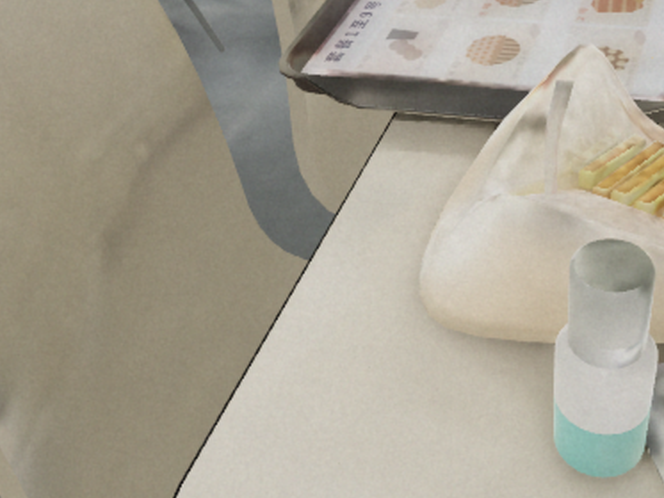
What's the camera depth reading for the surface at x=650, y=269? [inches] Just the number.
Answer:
10.0
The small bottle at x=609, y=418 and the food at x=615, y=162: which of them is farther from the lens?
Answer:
food
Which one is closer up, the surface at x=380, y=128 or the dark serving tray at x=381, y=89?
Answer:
dark serving tray at x=381, y=89
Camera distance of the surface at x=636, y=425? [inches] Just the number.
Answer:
11.6
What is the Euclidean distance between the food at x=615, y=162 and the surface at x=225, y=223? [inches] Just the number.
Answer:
19.5
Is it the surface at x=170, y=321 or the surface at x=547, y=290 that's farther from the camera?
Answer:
surface at x=170, y=321
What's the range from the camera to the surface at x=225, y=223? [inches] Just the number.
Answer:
32.1
